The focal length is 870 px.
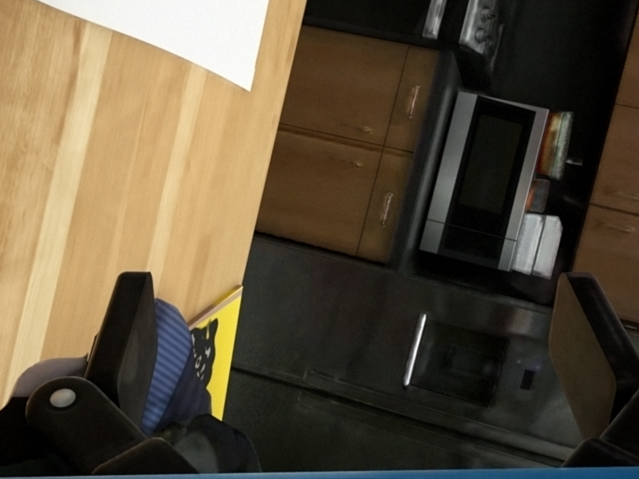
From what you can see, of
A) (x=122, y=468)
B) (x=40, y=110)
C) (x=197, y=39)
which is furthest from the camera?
(x=197, y=39)

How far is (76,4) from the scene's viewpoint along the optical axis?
40.5cm

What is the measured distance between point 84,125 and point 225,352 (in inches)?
13.18

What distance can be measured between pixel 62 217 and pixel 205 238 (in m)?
0.21

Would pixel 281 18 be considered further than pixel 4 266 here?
Yes

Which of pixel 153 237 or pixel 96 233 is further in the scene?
pixel 153 237

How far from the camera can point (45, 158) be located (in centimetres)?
41.5

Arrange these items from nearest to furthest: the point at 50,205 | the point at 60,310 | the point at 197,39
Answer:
the point at 50,205 → the point at 60,310 → the point at 197,39

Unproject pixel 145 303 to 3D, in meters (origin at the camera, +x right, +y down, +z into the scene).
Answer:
(-0.035, 0.013, 0.175)

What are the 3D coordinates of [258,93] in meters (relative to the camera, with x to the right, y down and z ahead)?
(-0.048, -0.115, 0.683)

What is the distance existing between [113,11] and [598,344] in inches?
13.65

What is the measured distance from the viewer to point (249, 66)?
641mm

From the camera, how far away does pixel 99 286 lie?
50.0cm

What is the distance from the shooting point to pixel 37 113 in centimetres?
40.1

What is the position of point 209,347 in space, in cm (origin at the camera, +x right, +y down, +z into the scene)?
(-8.7, 8.6, 69.5)

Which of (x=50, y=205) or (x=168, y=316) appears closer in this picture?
(x=50, y=205)

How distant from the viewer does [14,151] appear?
39.0 centimetres

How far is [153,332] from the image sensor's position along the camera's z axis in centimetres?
18.5

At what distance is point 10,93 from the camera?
1.238 ft

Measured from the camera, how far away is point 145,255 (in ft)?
1.81

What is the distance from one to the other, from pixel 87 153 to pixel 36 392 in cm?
32.7

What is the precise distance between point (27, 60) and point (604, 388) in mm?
309

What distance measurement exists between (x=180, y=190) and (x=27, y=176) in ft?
0.59
